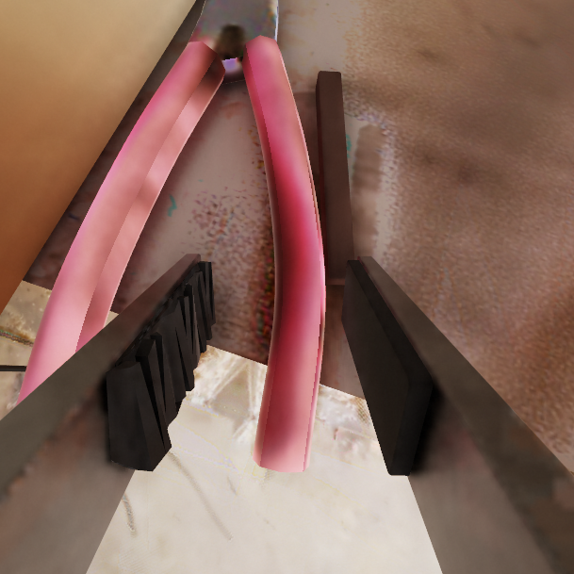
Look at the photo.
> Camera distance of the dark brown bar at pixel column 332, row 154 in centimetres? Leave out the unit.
10.9
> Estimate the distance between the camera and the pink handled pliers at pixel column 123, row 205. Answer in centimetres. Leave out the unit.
9.4
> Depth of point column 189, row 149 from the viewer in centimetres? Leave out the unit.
11.8
